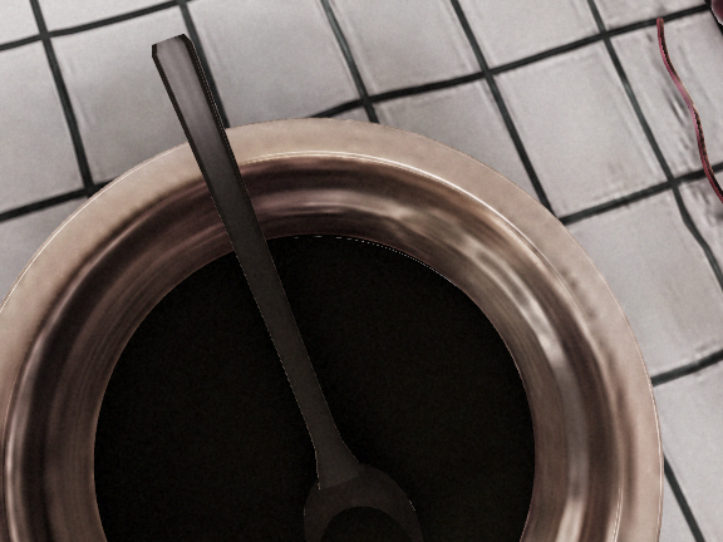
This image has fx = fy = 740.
Now find how far pixel (170, 427) is from the dark spoon seen at (369, 486).
A) 4.8 cm B) 10.0 cm C) 2.3 cm D) 1.1 cm
A
Now find how far pixel (505, 531) is from pixel (463, 211).
A) 7.5 cm B) 4.8 cm
A
Now find how far pixel (347, 149) is from pixel (578, 249).
A) 11.5 cm B) 25.0 cm C) 5.3 cm D) 54.5 cm
C
Now find how far pixel (466, 375) is from pixel (467, 301).
1.8 cm.
I want to know how far pixel (466, 375) is from the camera.
A) 9.1 cm B) 35.4 cm C) 17.9 cm D) 4.6 cm
C
